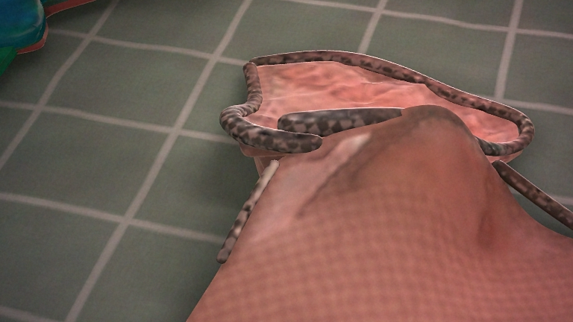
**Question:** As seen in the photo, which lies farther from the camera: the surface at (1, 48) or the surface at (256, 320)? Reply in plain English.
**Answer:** The surface at (1, 48) is further.

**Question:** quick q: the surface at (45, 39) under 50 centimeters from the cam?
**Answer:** yes

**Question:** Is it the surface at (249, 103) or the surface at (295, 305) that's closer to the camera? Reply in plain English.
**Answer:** Should be the surface at (295, 305).

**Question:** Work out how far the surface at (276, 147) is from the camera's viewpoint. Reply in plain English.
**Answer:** Roughly 25.4 centimeters from the viewpoint.

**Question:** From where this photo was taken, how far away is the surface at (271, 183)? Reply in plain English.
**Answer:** The depth is 25.0 centimeters.

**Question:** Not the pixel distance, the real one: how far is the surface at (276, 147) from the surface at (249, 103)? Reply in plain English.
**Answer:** Approximately 3.9 centimeters.

